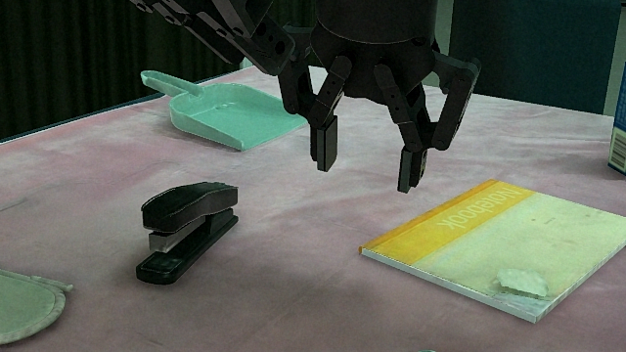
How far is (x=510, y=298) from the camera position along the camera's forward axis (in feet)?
1.775

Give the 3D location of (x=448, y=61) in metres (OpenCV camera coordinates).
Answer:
(0.084, -0.071, 0.479)

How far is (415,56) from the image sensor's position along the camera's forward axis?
0.476 metres

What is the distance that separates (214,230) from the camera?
2.031 ft

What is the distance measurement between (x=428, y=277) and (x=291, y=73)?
0.182 m

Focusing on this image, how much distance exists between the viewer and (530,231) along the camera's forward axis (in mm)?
648

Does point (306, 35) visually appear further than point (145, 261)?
No

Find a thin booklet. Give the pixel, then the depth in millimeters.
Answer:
(548,261), 596 millimeters

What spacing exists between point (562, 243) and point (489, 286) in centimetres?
10.8

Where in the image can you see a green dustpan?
[215,110]

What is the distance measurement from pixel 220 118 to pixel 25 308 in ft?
1.515

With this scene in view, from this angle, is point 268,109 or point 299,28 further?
point 268,109

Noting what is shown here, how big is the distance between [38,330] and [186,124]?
414mm

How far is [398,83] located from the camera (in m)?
0.486

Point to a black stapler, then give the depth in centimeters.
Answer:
(196,218), 57.6 centimeters

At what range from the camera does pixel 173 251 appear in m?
0.584

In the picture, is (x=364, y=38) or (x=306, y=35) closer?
(x=364, y=38)

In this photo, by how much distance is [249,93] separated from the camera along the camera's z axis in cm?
97.5

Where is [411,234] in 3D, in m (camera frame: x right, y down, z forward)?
(0.080, 0.048, 0.634)

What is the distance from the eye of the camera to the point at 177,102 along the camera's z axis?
2.977 ft
